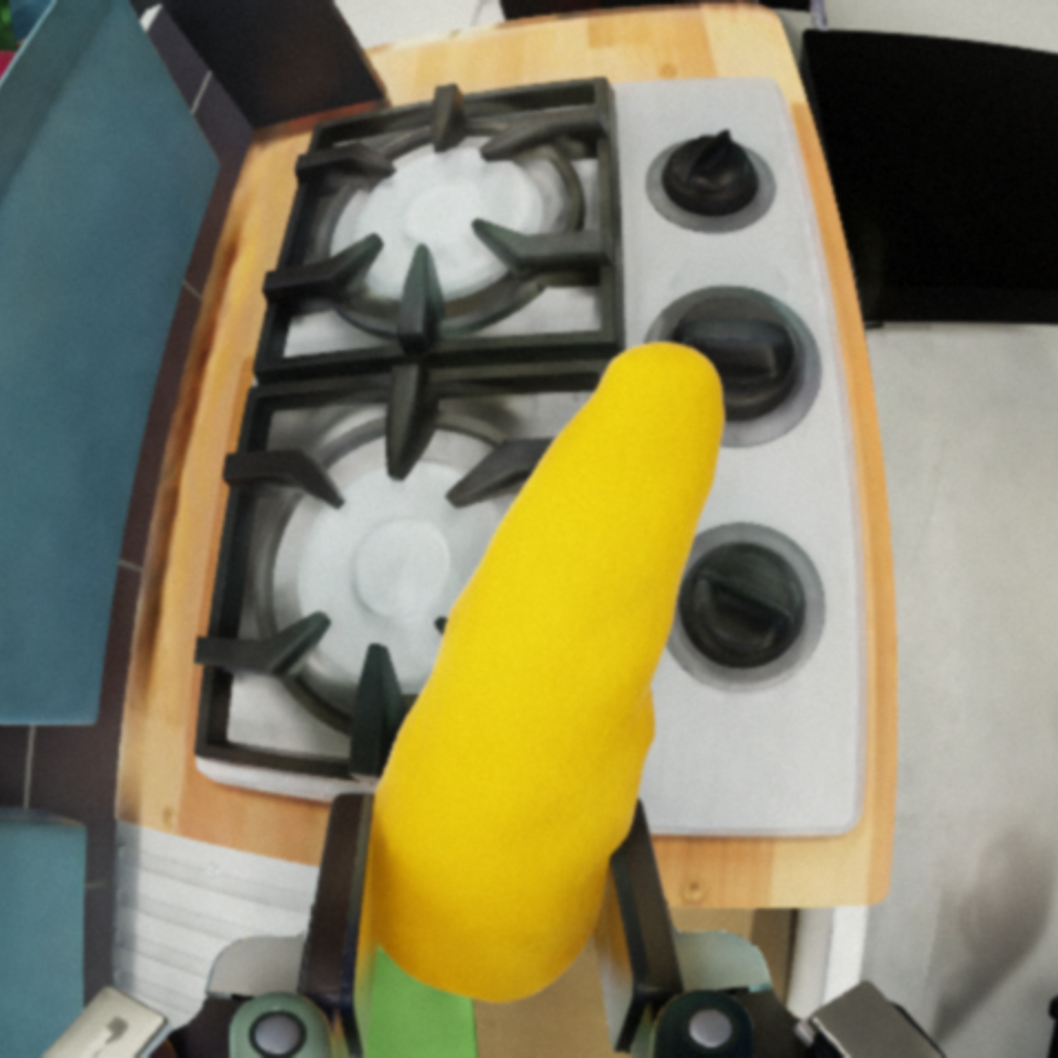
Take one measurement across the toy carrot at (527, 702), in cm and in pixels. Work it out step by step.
Real size: about 3.2 cm
Edge pixels: (432, 669), (649, 745)
Apparent size = sqrt((649 - 432)^2 + (745 - 669)^2) = 230 px
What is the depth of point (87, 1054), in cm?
5.9
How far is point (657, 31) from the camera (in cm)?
29.5
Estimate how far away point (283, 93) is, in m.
0.322
